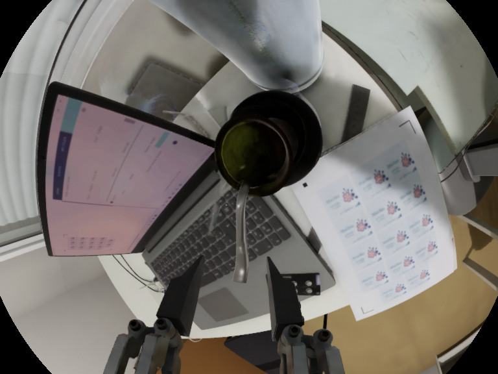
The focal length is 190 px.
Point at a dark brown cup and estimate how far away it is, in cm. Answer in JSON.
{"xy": [260, 134], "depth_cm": 15.7}
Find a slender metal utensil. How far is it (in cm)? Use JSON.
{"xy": [238, 271], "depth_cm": 14.1}
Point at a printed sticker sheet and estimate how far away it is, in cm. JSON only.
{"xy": [366, 184], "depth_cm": 21.4}
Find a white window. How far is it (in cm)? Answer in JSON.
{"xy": [85, 54], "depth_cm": 13.9}
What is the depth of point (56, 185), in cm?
13.1
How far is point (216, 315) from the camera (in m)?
0.333
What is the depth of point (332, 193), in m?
0.232
